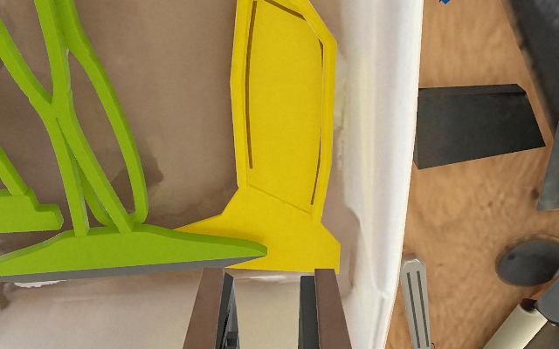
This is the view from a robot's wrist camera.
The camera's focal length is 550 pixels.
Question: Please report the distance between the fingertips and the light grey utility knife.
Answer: roughly 25.1 centimetres

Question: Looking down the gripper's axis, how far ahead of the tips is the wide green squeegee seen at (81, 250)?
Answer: roughly 14.0 centimetres

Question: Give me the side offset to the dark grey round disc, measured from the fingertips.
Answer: 15.7 centimetres to the right

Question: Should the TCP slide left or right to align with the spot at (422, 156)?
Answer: right

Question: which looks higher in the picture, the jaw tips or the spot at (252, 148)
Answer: the spot at (252, 148)

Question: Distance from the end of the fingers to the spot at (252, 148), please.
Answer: roughly 16.3 centimetres

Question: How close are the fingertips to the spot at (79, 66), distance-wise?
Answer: roughly 17.8 centimetres

